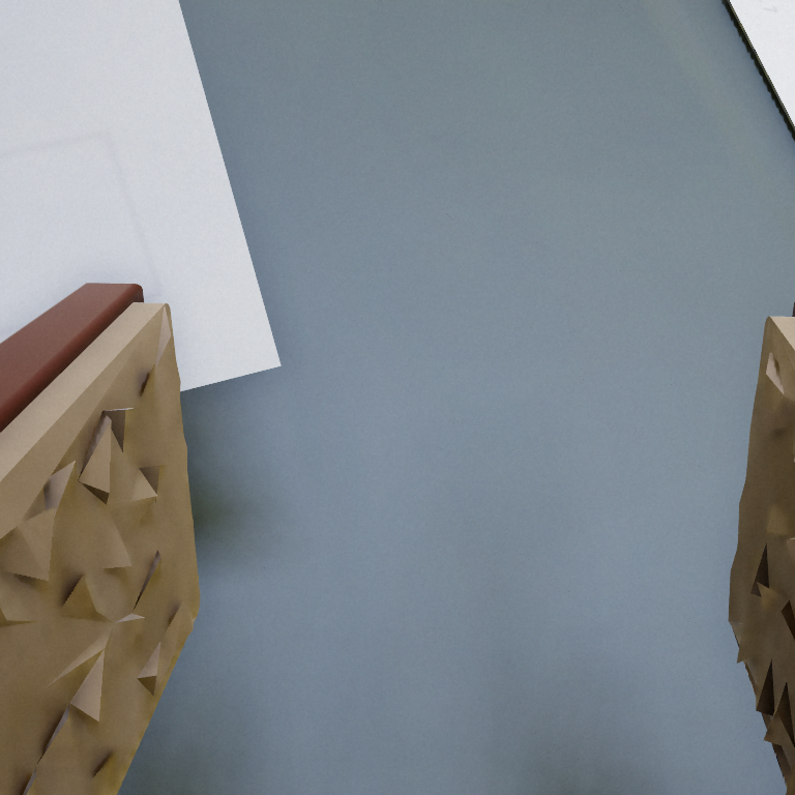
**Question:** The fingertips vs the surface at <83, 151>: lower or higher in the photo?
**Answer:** lower

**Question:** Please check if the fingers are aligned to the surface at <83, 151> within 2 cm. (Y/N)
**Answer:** N

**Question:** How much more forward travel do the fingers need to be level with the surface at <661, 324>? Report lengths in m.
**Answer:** 0.078 m

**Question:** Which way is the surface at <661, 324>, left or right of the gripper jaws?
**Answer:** right

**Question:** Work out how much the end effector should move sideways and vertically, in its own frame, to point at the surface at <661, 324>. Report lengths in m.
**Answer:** right: 0.025 m; down: 0.017 m

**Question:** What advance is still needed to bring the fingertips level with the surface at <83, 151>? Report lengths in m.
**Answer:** 0.022 m

